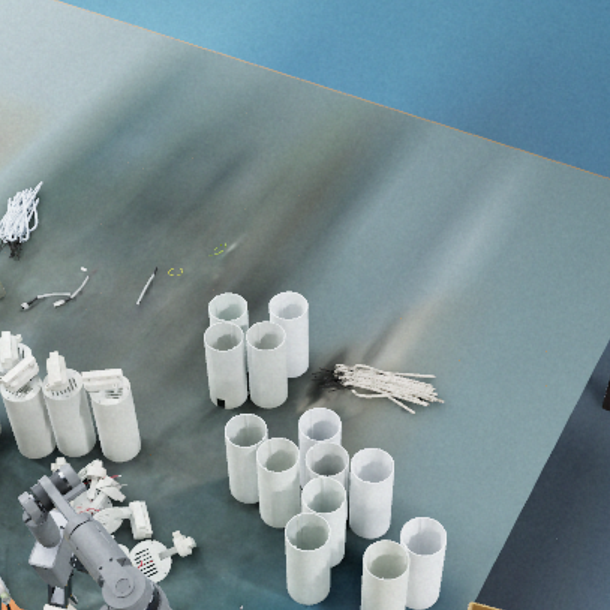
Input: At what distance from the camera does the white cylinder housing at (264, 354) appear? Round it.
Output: 8 ft
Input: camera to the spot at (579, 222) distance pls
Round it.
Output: 10 ft
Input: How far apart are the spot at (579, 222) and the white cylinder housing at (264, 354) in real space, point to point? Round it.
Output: 3 ft
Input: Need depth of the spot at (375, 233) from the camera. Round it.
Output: 10 ft
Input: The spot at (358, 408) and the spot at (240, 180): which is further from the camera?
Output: the spot at (240, 180)
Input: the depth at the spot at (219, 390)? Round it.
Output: 8 ft
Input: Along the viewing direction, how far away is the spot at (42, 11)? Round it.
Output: 12 ft
